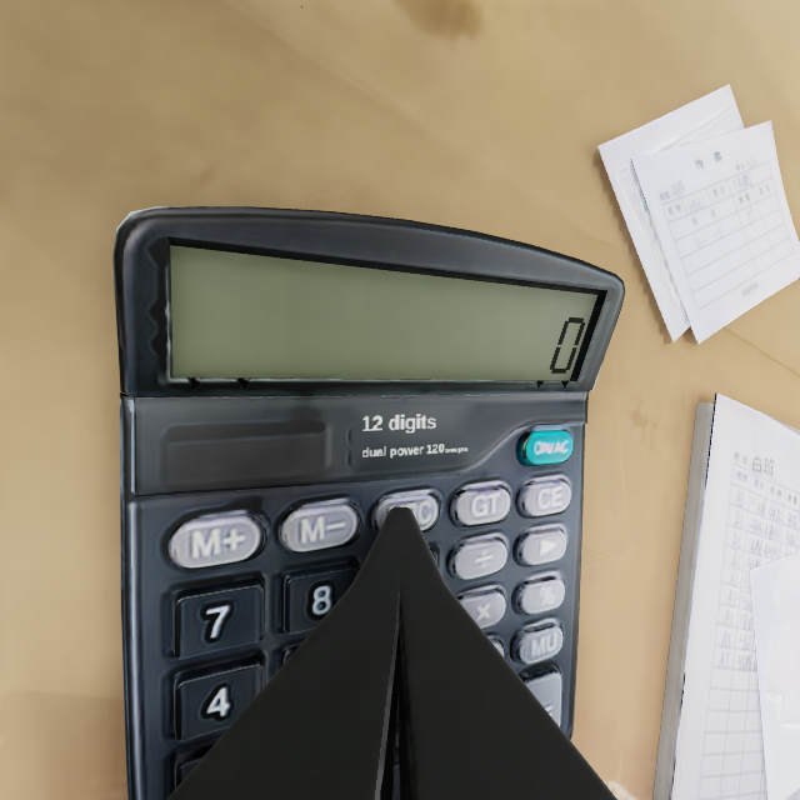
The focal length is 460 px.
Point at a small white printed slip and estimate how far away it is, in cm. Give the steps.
Location: (725, 195)
Opposite edges: (701, 141), (757, 304)
Size in the image = sqrt((757 - 701)**2 + (304 - 141)**2) = 172 px
Real size ~ 7.8 cm
Distance = focal length * real size / size in the image = 460 * 7.8 / 172 = 20.9 cm
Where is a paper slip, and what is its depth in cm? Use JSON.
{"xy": [696, 116], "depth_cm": 20.6}
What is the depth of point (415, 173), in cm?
14.5
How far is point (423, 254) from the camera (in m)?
0.097
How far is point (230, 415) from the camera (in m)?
0.094
